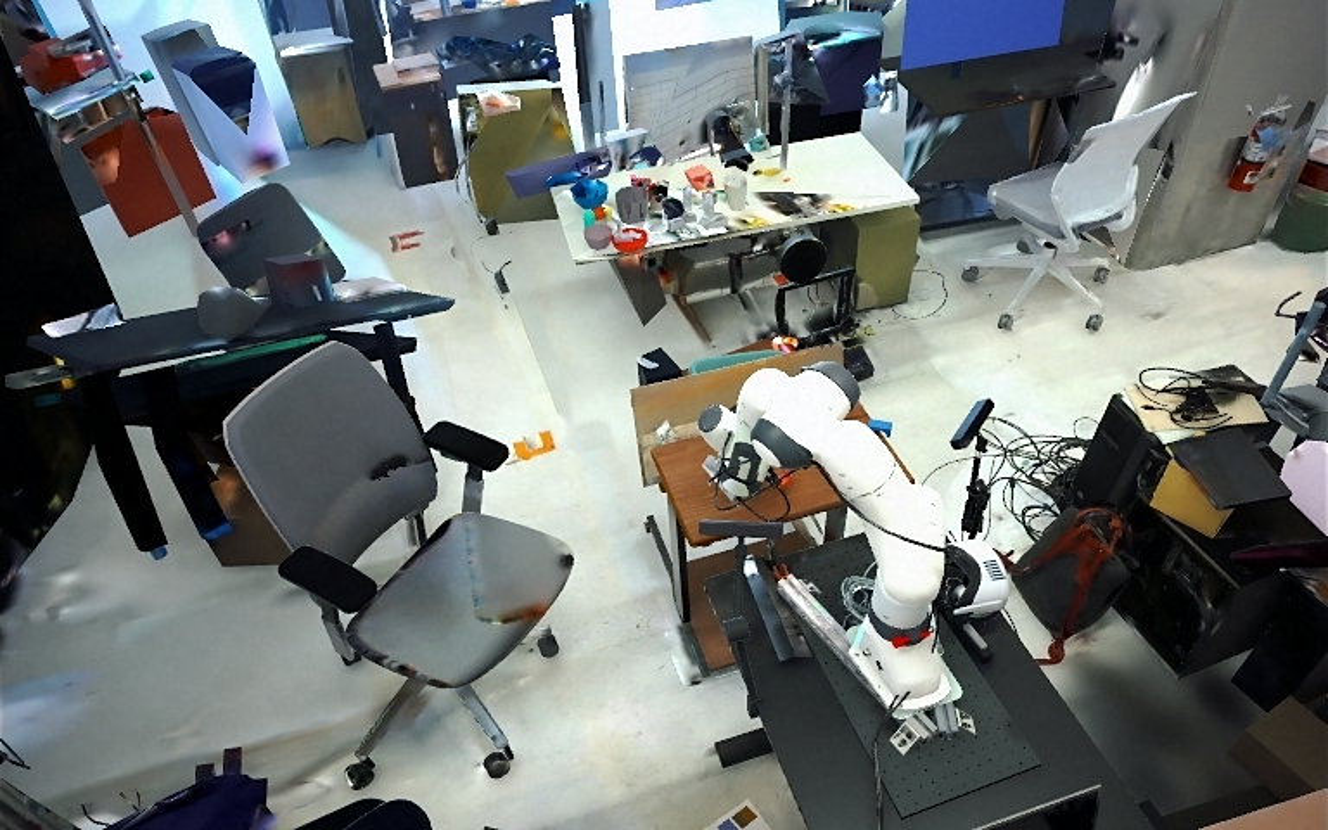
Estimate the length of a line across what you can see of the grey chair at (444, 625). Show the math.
Physical size: about 125.7 cm
Edge pixels: (343, 344), (499, 778)
Size in the image = sqrt((499 - 343)^2 + (778 - 344)^2) = 461 px
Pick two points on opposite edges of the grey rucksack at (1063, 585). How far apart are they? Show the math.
Physical size: about 36.2 cm
Edge pixels: (1023, 601), (1135, 557)
Size in the image = sqrt((1135 - 1023)^2 + (601 - 557)^2) = 120 px
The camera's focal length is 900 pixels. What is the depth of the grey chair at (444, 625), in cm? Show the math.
Distance from the camera = focal length * physical size / size in the image = 900 * 125.7 / 461 = 245.4 cm
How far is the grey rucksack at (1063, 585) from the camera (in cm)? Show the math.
Distance from the camera = focal length * physical size / size in the image = 900 * 36.2 / 120 = 271.5 cm
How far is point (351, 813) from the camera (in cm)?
198.2
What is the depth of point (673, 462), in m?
2.359
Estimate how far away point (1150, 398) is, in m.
2.740
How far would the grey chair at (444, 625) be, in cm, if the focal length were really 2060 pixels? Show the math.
Distance from the camera = focal length * physical size / size in the image = 2060 * 125.7 / 461 = 561.7 cm
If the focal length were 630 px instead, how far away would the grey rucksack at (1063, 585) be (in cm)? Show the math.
Distance from the camera = focal length * physical size / size in the image = 630 * 36.2 / 120 = 190.1 cm
